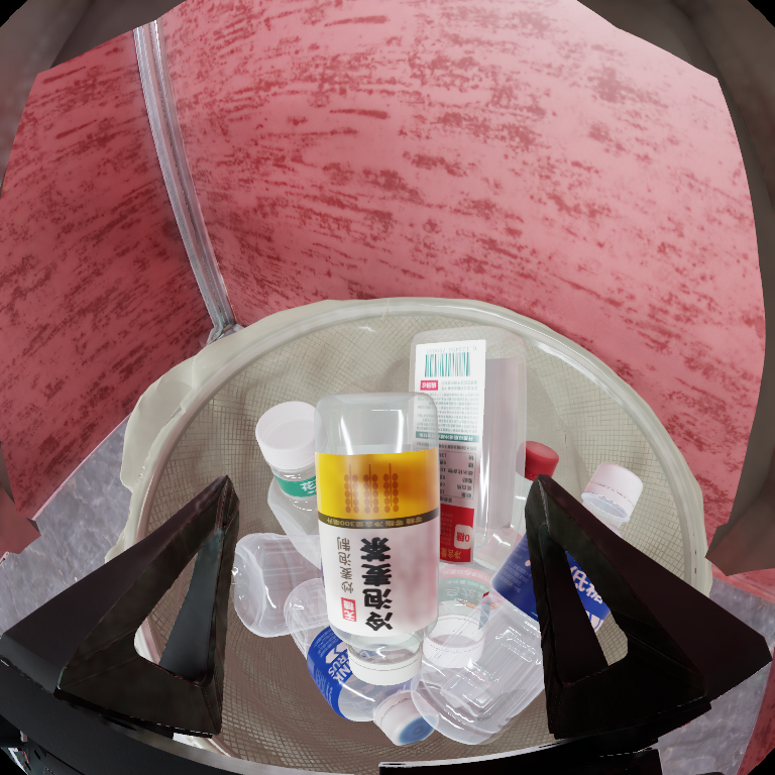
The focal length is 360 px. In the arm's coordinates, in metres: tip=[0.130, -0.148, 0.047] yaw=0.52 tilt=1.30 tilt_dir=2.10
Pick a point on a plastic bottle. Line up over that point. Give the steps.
Plastic bottle: pixel (373, 464)
Where the gripper would land: (384, 541)
Error right in the image ~ -0.004 m
Error up in the image ~ 0.025 m
Image right, in the arm's axes = (cos(yaw), sin(yaw)) = (cos(0.52), sin(0.52)) = (0.868, 0.497)
Image up, in the arm's axes = (-sin(yaw), cos(yaw)) = (-0.497, 0.868)
Move = error right * image right + error up * image up = -0.004 * (0.868, 0.497) + 0.025 * (-0.497, 0.868) = (-0.016, 0.020) m
New position = tip + move = (0.130, -0.148) + (-0.016, 0.020) = (0.114, -0.128) m
Distance to move = sqrt((-0.016)**2 + 0.020**2) = 0.026 m
Already lined up (within 0.02 m)? 0.026 >= 0.02, so no
